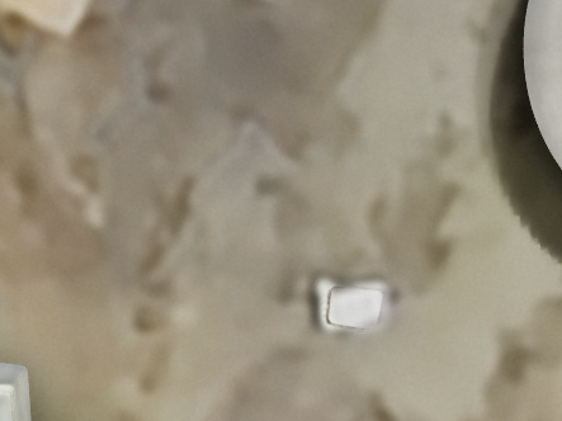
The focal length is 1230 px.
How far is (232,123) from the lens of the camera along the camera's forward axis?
0.785ft

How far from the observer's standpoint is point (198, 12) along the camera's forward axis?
0.237 metres

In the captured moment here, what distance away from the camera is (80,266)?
24.0cm

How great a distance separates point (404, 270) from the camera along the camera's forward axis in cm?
24.4

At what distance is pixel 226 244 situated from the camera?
0.792ft

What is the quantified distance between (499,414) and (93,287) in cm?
8.5

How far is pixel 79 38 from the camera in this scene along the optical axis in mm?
236

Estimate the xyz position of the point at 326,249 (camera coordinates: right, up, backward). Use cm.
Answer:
(0.9, -0.8, -24.2)

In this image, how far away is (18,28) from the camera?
23.5 centimetres

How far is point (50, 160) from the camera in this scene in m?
0.238

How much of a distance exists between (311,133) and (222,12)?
0.094ft

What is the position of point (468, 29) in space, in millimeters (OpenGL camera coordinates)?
(36, 34, -240)
